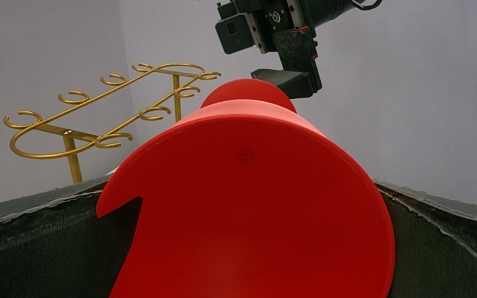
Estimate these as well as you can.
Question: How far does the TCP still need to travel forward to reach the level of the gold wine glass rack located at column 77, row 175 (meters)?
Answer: 0.159

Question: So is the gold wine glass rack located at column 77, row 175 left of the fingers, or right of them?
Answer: left

